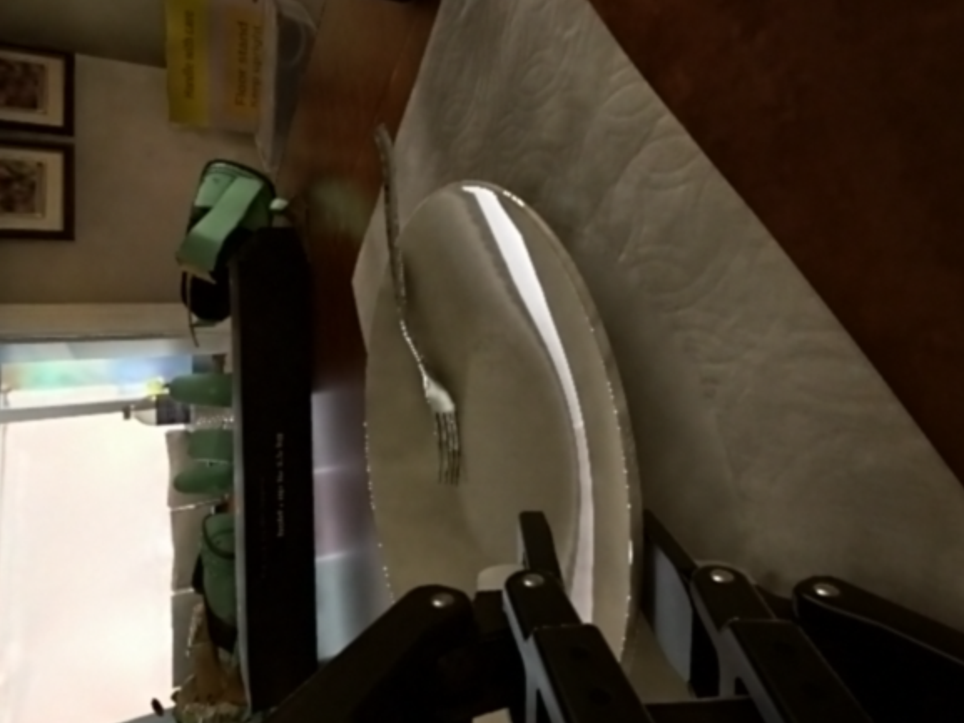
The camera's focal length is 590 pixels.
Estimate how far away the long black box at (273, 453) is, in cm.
56.8
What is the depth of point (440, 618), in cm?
10.4
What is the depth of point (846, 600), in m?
0.111
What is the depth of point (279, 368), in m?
0.577
